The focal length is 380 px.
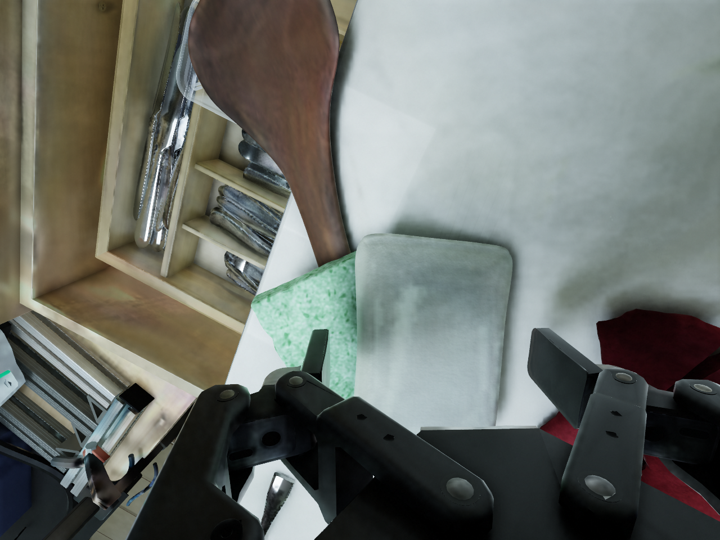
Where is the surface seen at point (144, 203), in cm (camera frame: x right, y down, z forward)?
(-23.3, -7.1, 40.9)

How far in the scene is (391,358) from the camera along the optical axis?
0.522 ft

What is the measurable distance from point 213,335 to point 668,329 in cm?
42.9

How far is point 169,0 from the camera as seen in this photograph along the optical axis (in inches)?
13.15

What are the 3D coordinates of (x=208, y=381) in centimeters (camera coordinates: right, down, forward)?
(-15.9, 11.6, 39.6)

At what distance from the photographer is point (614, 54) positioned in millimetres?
137

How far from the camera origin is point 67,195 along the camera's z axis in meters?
0.377

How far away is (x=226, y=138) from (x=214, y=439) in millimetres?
365

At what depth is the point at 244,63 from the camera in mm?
165

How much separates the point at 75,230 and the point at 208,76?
0.341 metres

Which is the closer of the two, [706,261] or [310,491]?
[310,491]

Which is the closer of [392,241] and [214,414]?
[214,414]

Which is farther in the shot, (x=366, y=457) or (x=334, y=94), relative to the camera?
(x=334, y=94)

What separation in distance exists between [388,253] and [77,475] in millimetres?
799

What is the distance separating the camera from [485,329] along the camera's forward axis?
0.164 metres

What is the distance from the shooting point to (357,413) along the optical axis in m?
0.089

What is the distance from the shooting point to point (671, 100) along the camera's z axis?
0.451 ft

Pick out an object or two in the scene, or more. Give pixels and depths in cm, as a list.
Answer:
- table knife (164, 140): 38.0 cm
- shiny metal utensil (273, 498): 26.4 cm
- brown wooden cooking spoon (290, 58): 15.8 cm
